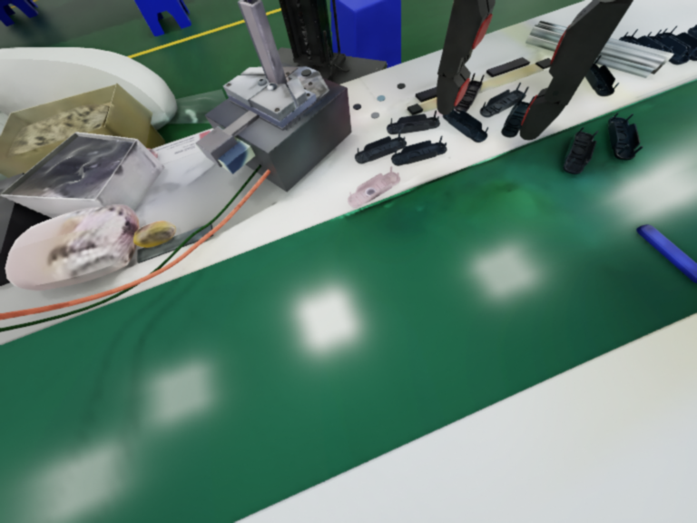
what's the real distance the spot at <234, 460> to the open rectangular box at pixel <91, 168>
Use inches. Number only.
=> 18.4
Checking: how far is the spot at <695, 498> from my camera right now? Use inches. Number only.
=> 8.0
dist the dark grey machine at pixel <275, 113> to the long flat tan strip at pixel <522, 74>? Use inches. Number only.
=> 18.7
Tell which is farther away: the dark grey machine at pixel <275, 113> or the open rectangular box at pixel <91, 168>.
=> open rectangular box
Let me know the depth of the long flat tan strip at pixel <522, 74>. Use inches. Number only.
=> 17.8
